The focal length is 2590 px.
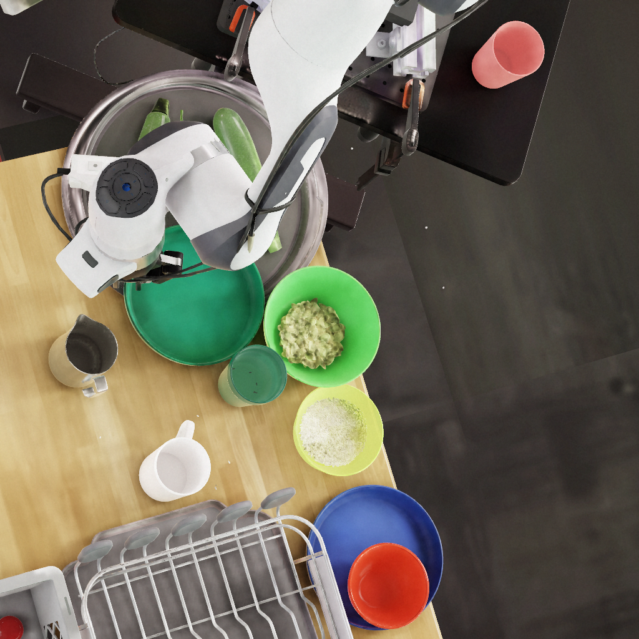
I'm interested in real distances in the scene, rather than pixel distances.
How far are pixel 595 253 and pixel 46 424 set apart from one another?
144.5 centimetres

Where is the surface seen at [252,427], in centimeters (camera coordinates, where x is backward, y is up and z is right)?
(-330.0, -13.8, -8.5)

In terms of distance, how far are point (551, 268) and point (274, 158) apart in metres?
1.551

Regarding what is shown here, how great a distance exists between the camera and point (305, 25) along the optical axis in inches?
108.72

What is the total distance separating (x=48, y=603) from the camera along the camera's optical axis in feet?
10.139

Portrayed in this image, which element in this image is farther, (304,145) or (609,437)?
(609,437)

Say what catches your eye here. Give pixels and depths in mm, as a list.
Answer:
- red bowl [381,601]: 3306 mm
- silver metal pitcher [77,364]: 3236 mm
- yellow bowl [310,399]: 3319 mm
- white cup [180,460]: 3255 mm
- dark green cup [259,385]: 3308 mm
- pink cup [522,55]: 3497 mm

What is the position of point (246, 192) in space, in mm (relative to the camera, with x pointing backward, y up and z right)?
(-2908, 142, -82)

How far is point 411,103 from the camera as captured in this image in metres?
3.429

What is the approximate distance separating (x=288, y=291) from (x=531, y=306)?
3.517 feet

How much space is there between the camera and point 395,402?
4.202 meters

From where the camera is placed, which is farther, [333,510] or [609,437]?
[609,437]

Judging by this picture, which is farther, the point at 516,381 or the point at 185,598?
the point at 516,381

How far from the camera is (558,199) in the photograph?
172.46 inches

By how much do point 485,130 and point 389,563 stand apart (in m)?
0.612

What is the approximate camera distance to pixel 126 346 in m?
3.264

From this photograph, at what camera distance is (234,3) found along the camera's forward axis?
3.393 meters

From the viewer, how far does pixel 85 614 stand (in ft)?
10.019
